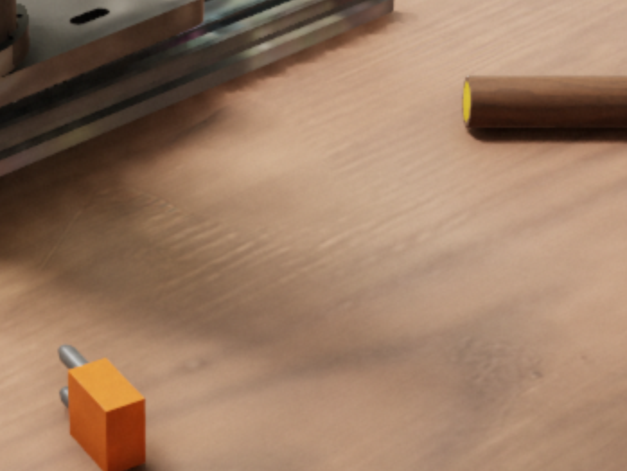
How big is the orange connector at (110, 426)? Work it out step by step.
Physical size: about 3.1 cm
Edge pixels: (92, 361), (123, 470)
Apparent size = sqrt((123 - 92)^2 + (470 - 361)^2) = 113 px
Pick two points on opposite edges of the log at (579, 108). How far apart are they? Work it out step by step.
Physical size: about 1.8 cm
Edge pixels: (579, 75), (579, 127)
Apparent size = 127 - 75 = 52 px
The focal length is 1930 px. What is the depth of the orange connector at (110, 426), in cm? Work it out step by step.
Distance from the camera = focal length * physical size / apparent size = 1930 * 3.1 / 113 = 52.9 cm
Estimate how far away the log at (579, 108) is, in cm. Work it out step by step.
Distance from the camera = focal length * physical size / apparent size = 1930 * 1.8 / 52 = 66.8 cm
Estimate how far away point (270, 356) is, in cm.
56.9
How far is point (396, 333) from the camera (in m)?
0.580
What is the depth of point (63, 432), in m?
0.537
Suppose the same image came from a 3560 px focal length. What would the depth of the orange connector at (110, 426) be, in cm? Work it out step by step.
Distance from the camera = focal length * physical size / apparent size = 3560 * 3.1 / 113 = 97.7 cm
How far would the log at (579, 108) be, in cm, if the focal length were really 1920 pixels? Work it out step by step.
Distance from the camera = focal length * physical size / apparent size = 1920 * 1.8 / 52 = 66.5 cm
